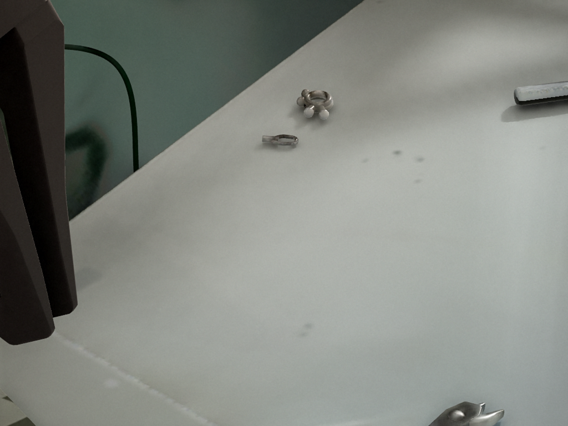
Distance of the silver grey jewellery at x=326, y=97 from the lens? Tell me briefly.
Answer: About 635mm.
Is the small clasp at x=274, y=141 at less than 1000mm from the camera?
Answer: yep
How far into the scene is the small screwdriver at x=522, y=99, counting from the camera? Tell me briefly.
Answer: Somewhere near 630mm.
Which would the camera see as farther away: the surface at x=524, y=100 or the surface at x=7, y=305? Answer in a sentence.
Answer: The surface at x=524, y=100, it's more distant.
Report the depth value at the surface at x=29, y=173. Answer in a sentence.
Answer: It's roughly 440mm from the lens.
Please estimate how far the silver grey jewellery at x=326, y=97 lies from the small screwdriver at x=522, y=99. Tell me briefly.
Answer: About 70mm, straight-line.
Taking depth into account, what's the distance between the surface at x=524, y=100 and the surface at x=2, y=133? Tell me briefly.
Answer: About 262mm.
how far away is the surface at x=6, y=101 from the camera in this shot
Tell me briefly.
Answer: Somewhere near 432mm.
